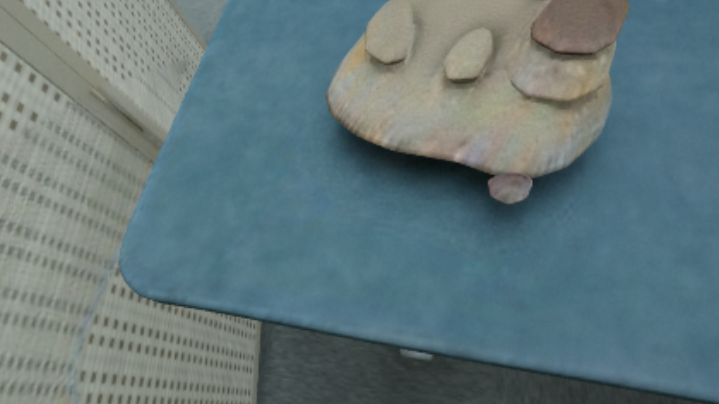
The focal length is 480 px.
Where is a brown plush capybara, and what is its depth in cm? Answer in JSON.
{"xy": [471, 81], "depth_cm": 36.6}
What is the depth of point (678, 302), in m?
0.350
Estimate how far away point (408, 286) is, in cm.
39.0
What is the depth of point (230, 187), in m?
0.468
